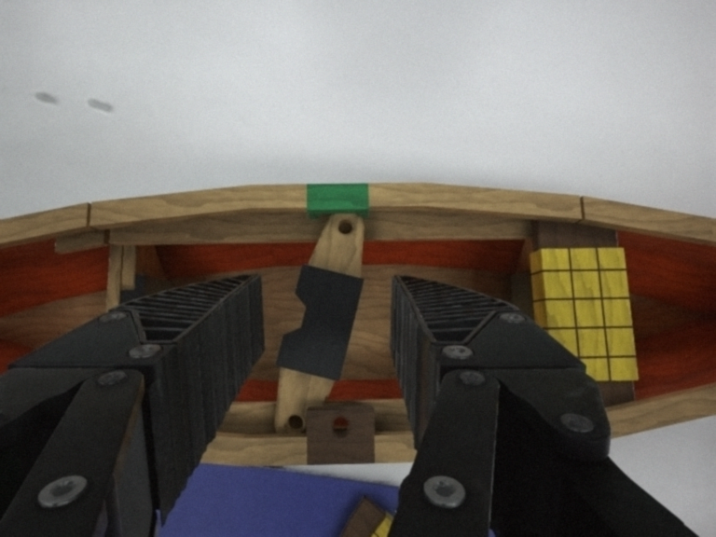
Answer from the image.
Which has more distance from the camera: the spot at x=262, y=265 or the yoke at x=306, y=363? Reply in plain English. The spot at x=262, y=265, by depth.
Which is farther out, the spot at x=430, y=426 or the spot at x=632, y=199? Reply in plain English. The spot at x=632, y=199 is deeper.
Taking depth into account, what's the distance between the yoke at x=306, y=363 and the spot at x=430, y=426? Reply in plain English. The distance is about 3.9 inches.
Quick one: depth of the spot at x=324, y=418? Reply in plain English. I'd estimate 5.5 inches.
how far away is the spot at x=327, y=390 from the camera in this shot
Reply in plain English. It's 5.8 inches away.
